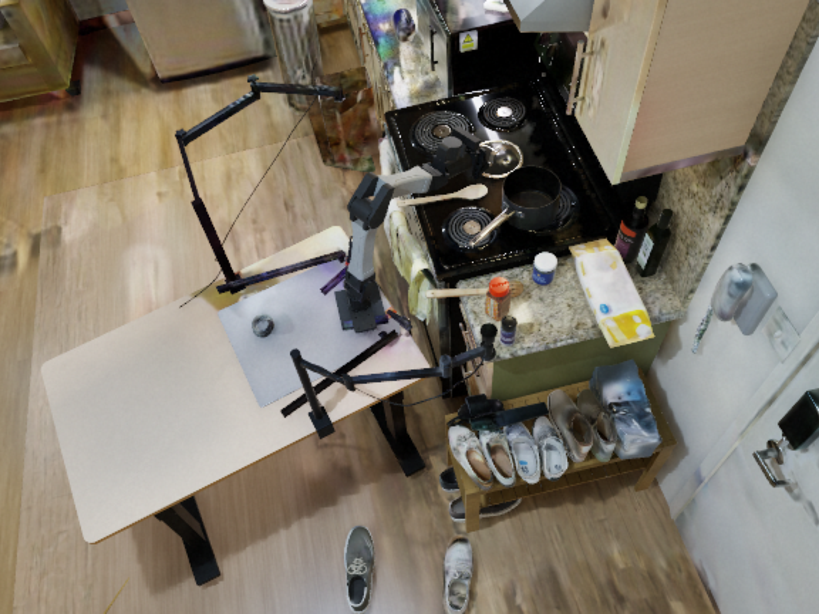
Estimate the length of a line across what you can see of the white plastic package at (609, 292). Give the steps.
True span: about 14.2 cm
Endpoints: (588, 302), (632, 282)
Apparent span = sqrt((632 - 588)^2 + (302 - 282)^2) = 48 px
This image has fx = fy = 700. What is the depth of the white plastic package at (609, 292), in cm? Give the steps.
Depth = focal length * true span / apparent span = 700 * 14.2 / 48 = 207.1 cm
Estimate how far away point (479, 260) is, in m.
2.161
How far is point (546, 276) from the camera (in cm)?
211.6
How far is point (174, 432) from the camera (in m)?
2.048
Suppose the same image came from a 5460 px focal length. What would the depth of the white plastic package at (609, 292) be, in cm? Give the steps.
Depth = focal length * true span / apparent span = 5460 * 14.2 / 48 = 1615.2 cm
